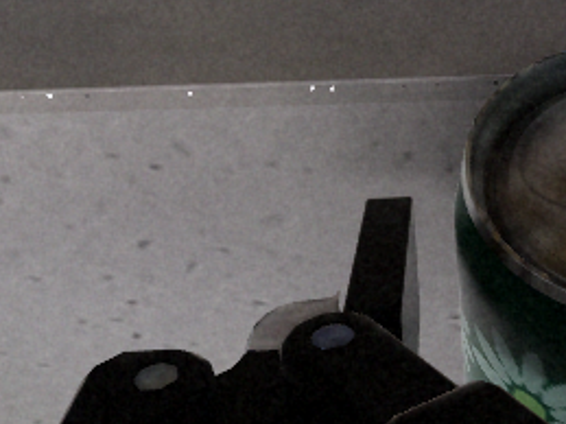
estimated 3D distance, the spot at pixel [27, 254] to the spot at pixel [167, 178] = 38 millimeters
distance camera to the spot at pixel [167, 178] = 195 millimeters
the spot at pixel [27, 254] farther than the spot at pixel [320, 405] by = 106 millimeters
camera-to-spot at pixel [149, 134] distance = 187 millimeters
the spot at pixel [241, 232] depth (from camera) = 205 millimeters
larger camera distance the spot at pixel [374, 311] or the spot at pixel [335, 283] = the spot at pixel [335, 283]
